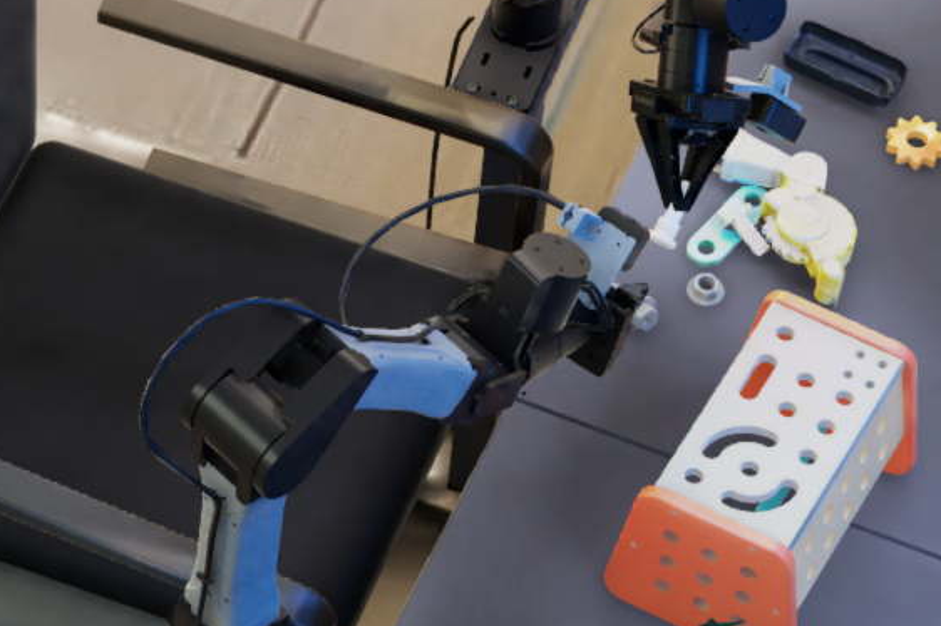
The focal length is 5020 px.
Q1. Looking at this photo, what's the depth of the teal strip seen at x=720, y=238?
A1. About 4.40 m

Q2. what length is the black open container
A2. About 0.11 m

